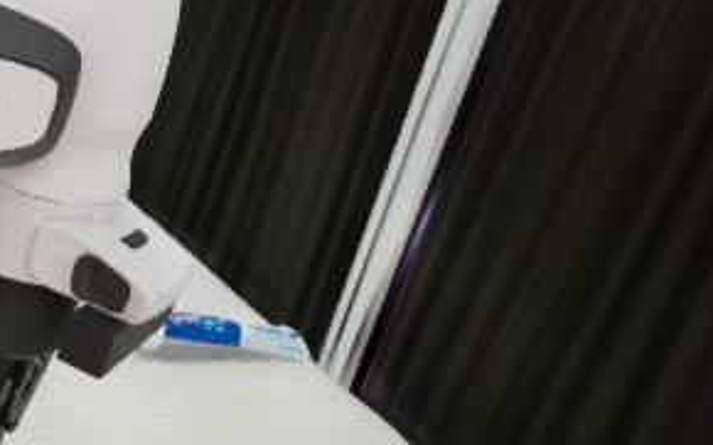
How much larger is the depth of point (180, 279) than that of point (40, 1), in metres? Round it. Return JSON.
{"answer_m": 0.09}
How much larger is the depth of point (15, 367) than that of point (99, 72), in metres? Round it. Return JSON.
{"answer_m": 0.10}
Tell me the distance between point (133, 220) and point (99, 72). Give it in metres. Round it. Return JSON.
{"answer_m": 0.10}
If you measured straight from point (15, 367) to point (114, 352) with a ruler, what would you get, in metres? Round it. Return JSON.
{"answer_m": 0.10}
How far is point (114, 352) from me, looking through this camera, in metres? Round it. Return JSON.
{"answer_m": 0.56}
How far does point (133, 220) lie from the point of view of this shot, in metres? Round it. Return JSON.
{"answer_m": 0.60}
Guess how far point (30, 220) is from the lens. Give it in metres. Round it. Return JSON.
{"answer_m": 0.55}
